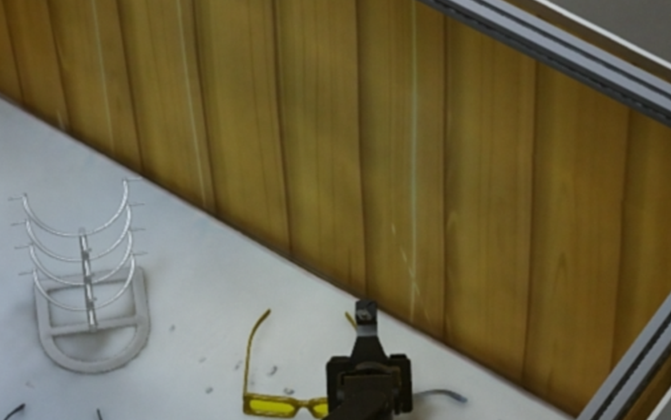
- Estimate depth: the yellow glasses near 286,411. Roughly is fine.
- 13 feet
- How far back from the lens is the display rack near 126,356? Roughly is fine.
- 13 feet
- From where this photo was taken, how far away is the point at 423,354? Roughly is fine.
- 13 feet
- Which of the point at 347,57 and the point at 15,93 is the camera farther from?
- The point at 15,93
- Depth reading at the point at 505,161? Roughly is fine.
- 12 feet
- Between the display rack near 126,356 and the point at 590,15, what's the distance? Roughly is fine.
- 5 feet
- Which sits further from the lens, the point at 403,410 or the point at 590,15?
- The point at 590,15
